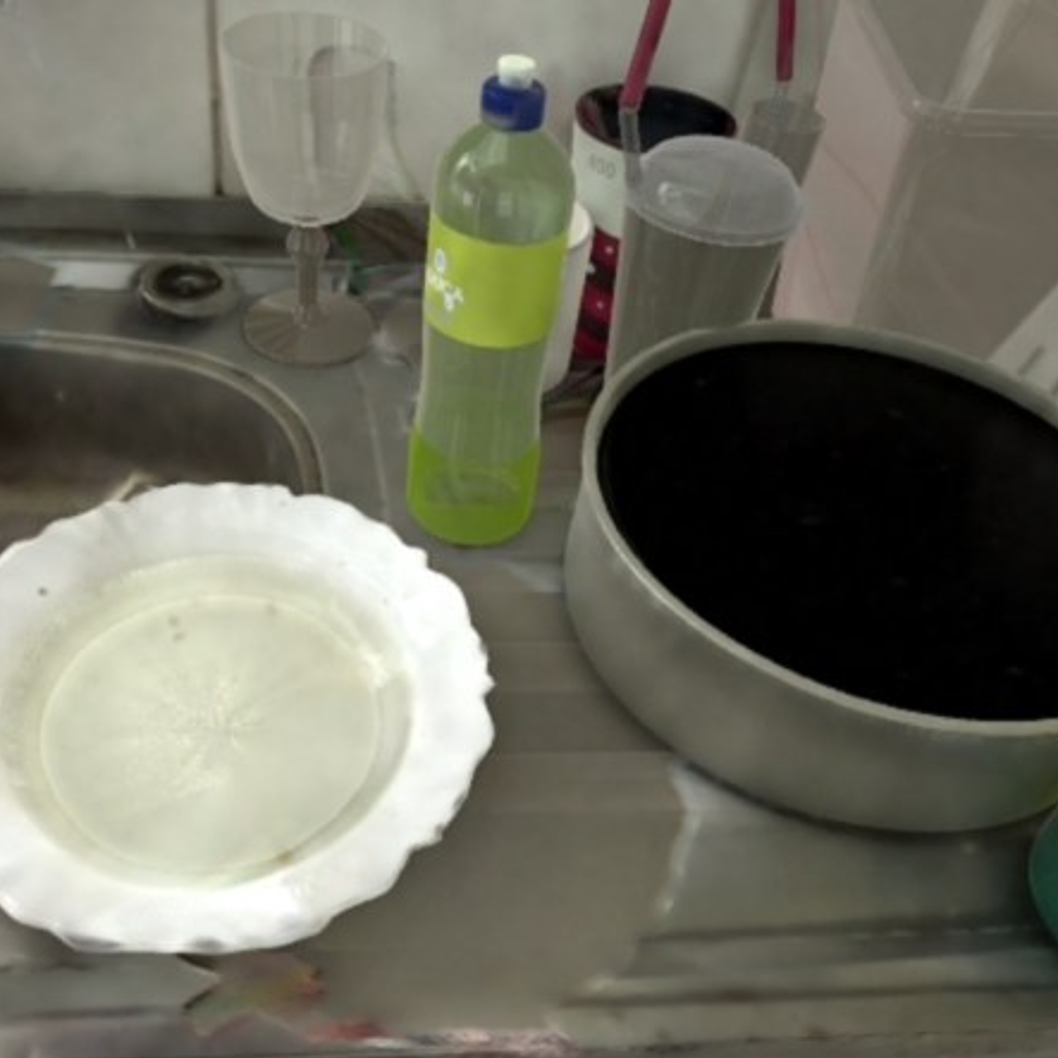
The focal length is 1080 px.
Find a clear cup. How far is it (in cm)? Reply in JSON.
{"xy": [665, 304], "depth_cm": 53.8}
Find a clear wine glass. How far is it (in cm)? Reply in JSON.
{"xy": [309, 115], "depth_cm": 52.7}
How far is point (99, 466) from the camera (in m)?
0.686
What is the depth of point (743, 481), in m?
0.476
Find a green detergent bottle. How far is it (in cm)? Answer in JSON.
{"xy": [478, 170], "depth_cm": 41.5}
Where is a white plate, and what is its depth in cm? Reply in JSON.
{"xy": [199, 689], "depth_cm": 45.3}
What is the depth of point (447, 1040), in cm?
35.9
